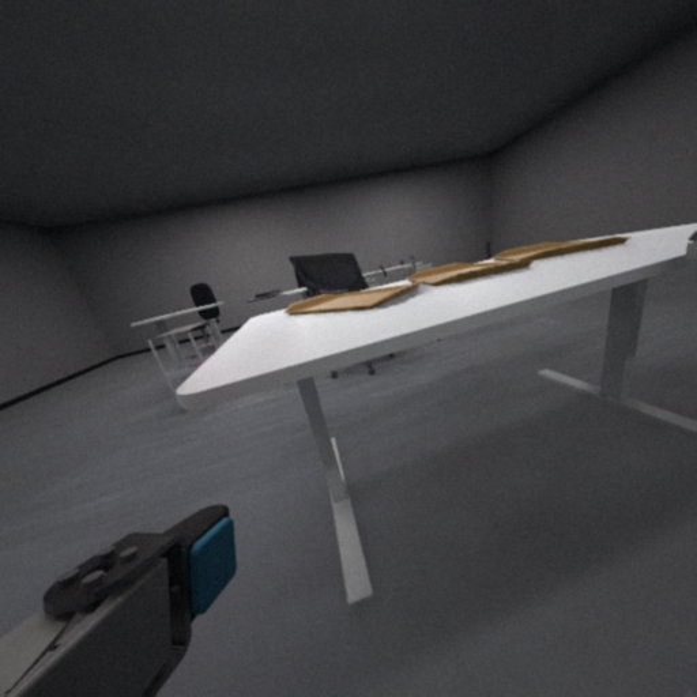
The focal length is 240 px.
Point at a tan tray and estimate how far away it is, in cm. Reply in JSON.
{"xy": [326, 301], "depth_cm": 96.5}
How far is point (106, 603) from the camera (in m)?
0.058
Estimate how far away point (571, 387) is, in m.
1.252
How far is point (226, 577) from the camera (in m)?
0.089
